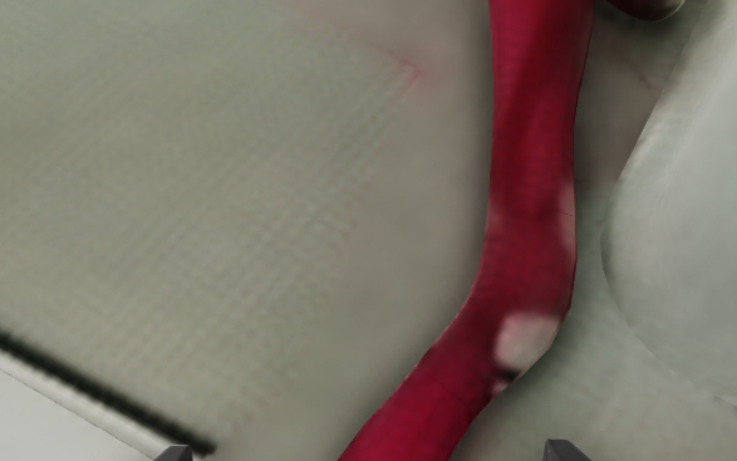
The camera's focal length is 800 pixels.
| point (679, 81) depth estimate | 0.159 m |
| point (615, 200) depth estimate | 0.148 m |
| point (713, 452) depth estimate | 0.130 m |
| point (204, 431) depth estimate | 0.130 m |
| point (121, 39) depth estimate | 0.164 m |
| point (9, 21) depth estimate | 0.166 m |
